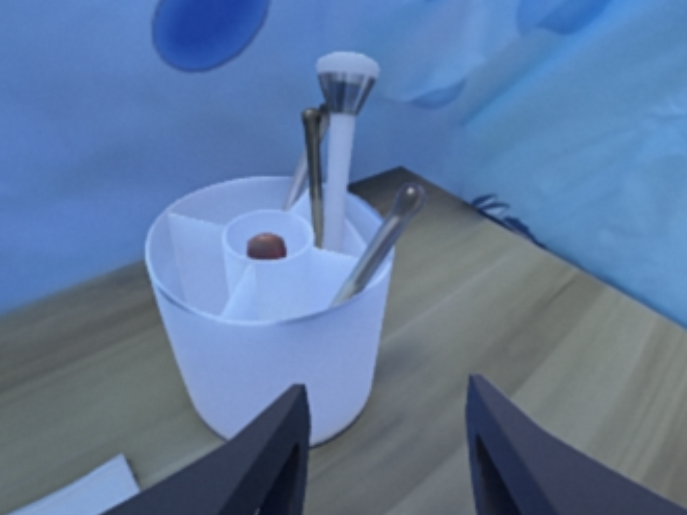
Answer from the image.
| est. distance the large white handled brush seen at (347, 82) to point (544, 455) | 8.2 inches |
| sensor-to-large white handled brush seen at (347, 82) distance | 9.0 inches |
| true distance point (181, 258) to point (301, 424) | 6.6 inches |
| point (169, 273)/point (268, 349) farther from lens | Point (169, 273) |
